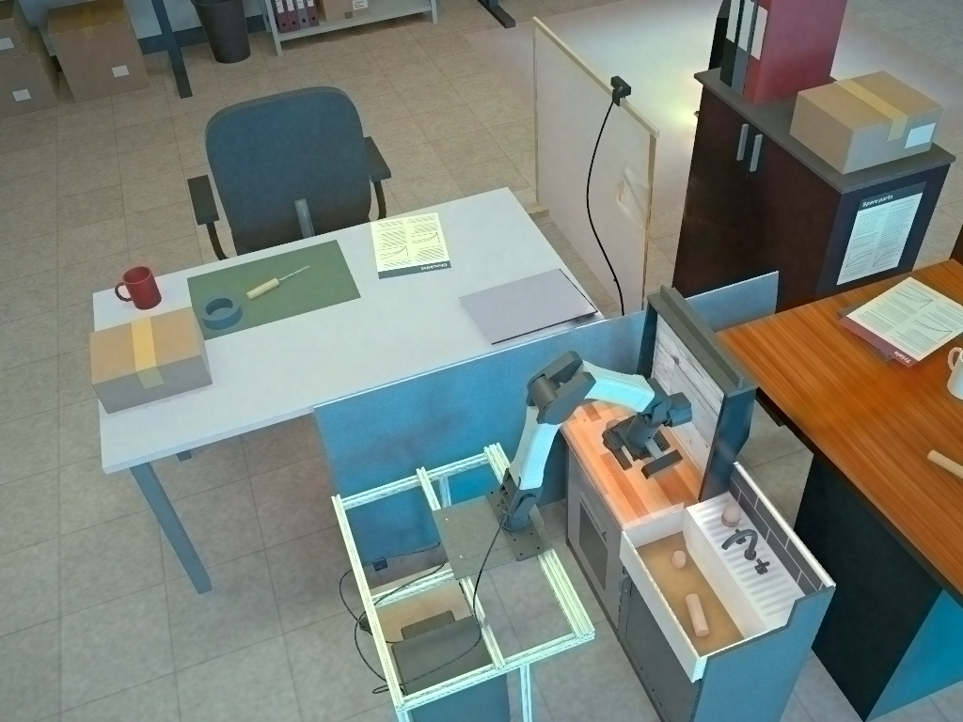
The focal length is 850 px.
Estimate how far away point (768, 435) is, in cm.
284.0
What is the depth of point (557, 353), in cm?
222.0
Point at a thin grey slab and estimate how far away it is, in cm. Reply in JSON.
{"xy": [506, 306], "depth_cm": 229.4}
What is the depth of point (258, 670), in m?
2.352
